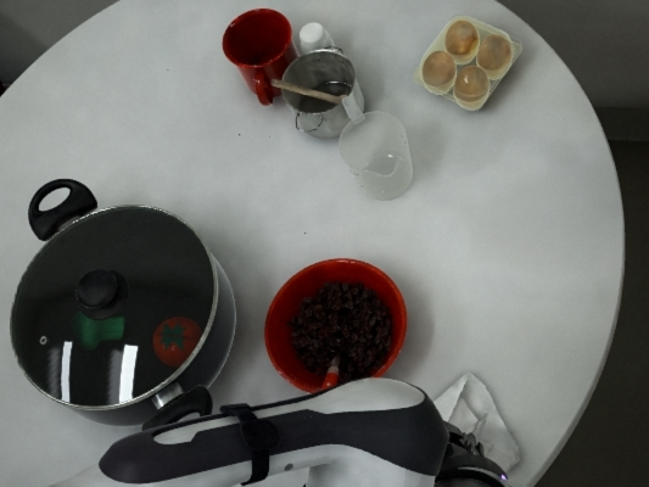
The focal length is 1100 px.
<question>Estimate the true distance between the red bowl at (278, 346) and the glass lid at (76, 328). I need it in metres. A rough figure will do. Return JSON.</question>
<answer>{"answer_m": 0.2}</answer>
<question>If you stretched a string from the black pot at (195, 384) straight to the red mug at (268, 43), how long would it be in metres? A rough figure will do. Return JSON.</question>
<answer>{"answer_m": 0.5}</answer>
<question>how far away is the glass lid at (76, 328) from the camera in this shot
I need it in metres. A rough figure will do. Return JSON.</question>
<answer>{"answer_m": 1.2}</answer>
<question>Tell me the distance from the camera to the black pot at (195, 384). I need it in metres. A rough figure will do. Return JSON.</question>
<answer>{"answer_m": 1.2}</answer>
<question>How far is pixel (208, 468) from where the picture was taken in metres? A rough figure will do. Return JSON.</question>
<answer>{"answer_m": 0.7}</answer>
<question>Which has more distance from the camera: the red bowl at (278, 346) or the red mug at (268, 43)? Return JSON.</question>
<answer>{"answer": "red mug"}</answer>
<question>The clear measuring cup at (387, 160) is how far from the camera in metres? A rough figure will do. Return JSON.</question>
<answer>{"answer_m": 1.4}</answer>
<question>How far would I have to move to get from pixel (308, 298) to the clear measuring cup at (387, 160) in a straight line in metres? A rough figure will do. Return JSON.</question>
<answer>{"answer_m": 0.2}</answer>
